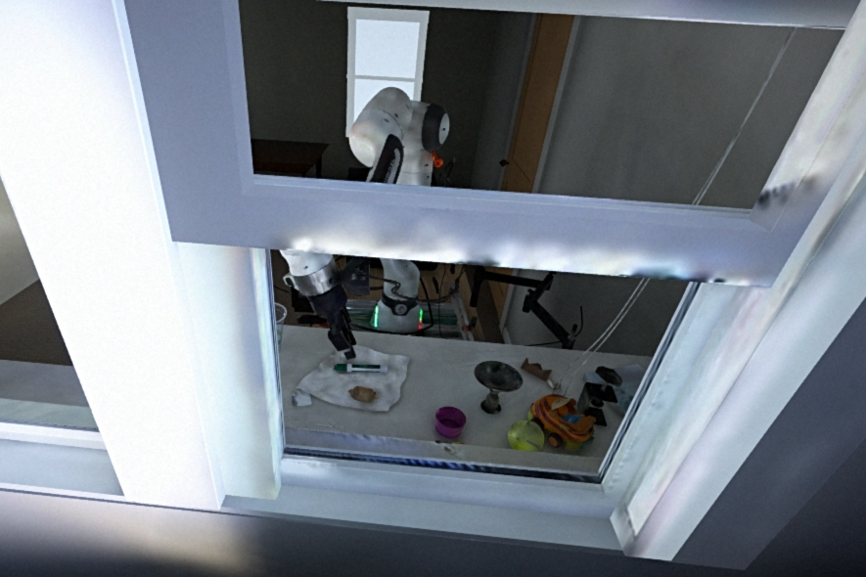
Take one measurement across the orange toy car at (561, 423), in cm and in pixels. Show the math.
Actual span ≈ 8.5 cm
Endpoints: (547, 440), (574, 408)
Span in pixels = √((574 − 547)² + (440 − 408)²) = 42 px
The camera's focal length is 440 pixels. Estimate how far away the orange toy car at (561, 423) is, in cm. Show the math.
Distance = focal length × actual span ÷ span in pixels = 440 × 8.5 ÷ 42 = 89.0 cm
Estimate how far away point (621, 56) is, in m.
1.699
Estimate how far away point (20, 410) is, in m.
0.775
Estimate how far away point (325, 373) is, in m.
0.992
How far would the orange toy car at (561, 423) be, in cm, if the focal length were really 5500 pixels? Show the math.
Distance = focal length × actual span ÷ span in pixels = 5500 × 8.5 ÷ 42 = 1113.1 cm
